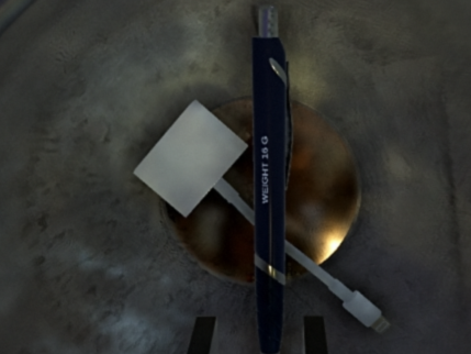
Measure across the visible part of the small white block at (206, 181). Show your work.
Physical size ~ 3.6 cm
Opposite edges: (180, 213), (242, 140)
Apparent size = sqrt((242 - 180)**2 + (213 - 140)**2) = 96 px
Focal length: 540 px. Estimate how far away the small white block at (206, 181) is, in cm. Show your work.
Distance = focal length * physical size / apparent size = 540 * 3.6 / 96 = 20.2 cm
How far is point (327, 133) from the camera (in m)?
0.22
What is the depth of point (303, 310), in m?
0.23
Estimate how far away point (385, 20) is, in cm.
17.4
